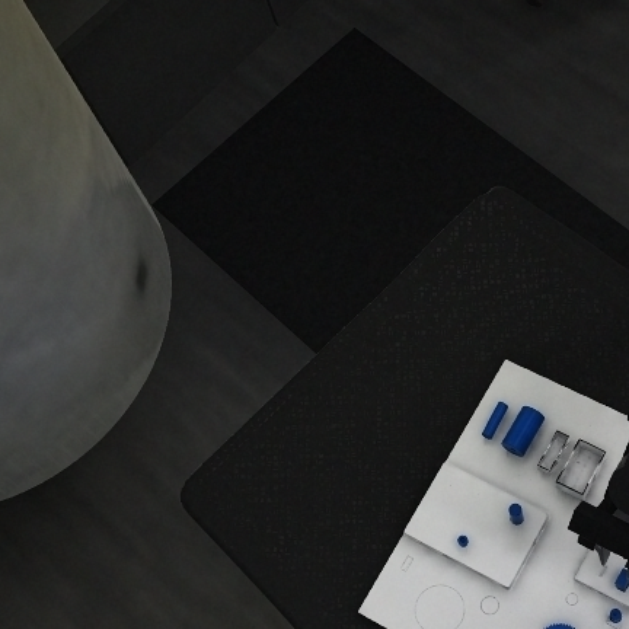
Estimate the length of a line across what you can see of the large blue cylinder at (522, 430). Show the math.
True span ~ 6.4 cm
Edges: (510, 452), (535, 409)
Apparent span = sqrt((535 - 510)**2 + (452 - 409)**2) = 50 px
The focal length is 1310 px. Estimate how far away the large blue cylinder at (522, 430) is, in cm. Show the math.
Distance from the camera = focal length * true span / apparent span = 1310 * 6.4 / 50 = 167.7 cm
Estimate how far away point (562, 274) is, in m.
1.792
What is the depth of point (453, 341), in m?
1.768
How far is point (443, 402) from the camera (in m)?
1.730
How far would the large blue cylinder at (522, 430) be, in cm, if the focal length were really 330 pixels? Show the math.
Distance from the camera = focal length * true span / apparent span = 330 * 6.4 / 50 = 42.2 cm
